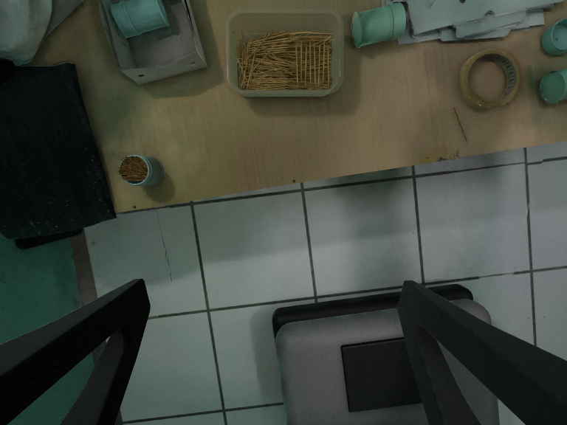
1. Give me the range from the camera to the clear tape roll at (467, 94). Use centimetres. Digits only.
50.8
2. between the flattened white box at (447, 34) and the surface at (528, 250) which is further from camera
surface at (528, 250)
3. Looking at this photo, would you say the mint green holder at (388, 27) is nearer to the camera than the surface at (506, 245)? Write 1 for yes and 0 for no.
1
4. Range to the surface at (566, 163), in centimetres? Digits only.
82.2
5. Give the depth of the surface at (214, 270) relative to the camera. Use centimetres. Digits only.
84.1
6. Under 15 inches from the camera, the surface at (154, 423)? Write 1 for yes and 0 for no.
0
